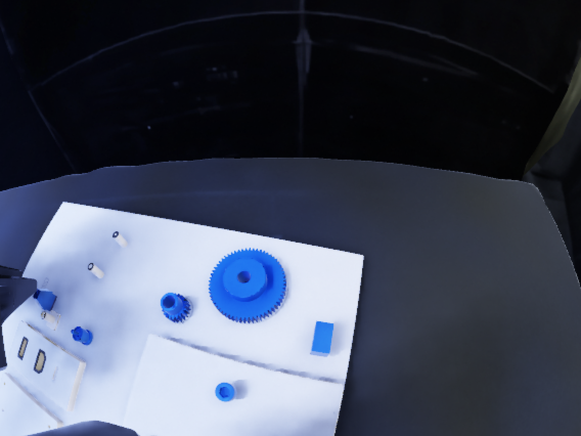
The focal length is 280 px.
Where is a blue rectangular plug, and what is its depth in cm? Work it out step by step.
Position in the image: (321, 341)
Edges: (319, 356), (324, 322)
Apparent span = √((324 - 319)² + (356 - 322)²) = 34 px
Real span ≈ 2.3 cm
Depth = focal length · real span / apparent span = 280 · 2.3 / 34 = 18.9 cm
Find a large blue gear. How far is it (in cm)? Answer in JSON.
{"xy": [249, 296], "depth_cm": 19.8}
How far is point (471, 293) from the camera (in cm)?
22.5
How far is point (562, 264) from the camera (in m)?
0.238
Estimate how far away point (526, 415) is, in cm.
16.3
